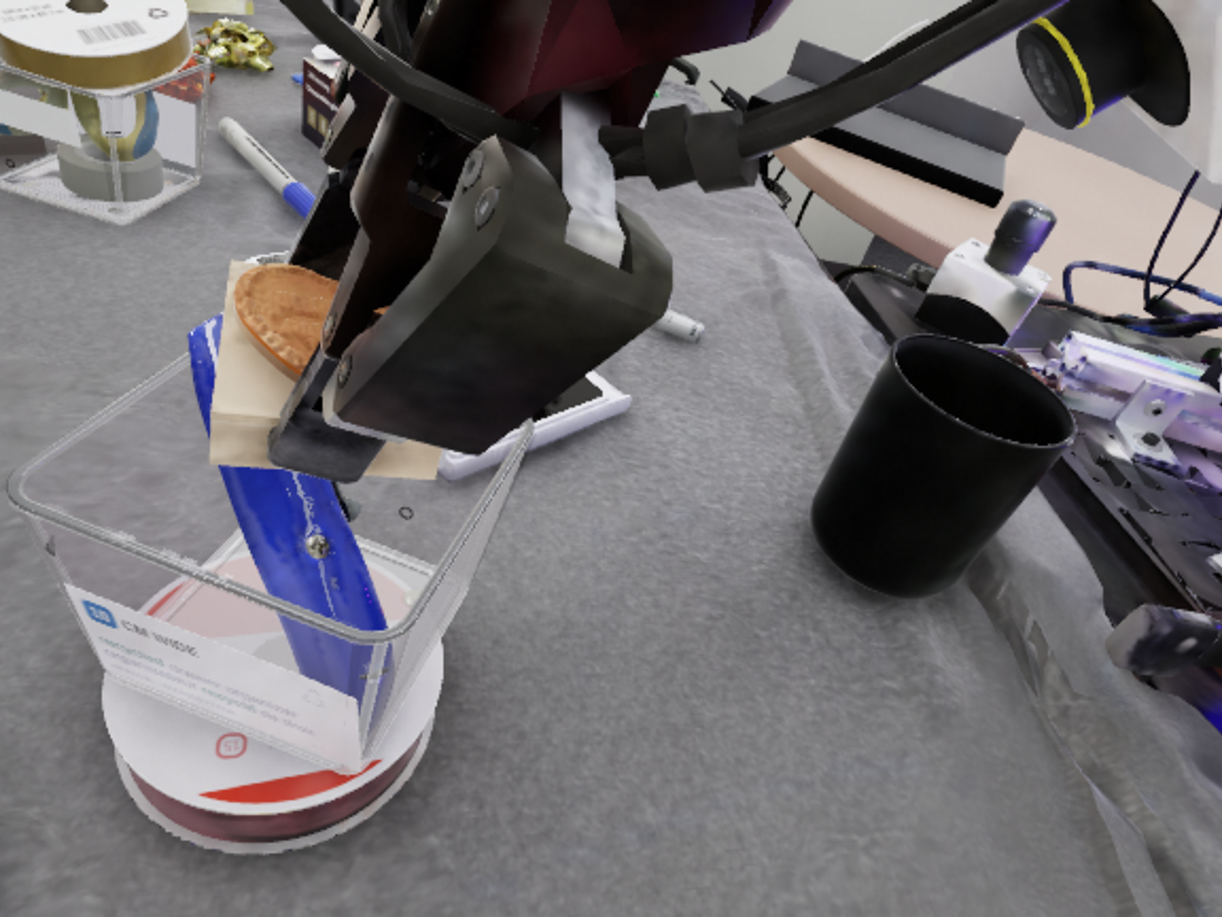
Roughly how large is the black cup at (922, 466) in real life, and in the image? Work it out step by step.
Actual size ≈ 12.7 cm
Edges: (840, 570), (1009, 359)
Size in pixels = sqrt((1009 - 840)^2 + (570 - 359)^2) = 270 px
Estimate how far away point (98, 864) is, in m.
0.221
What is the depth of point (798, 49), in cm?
124.9
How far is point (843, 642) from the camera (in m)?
0.358
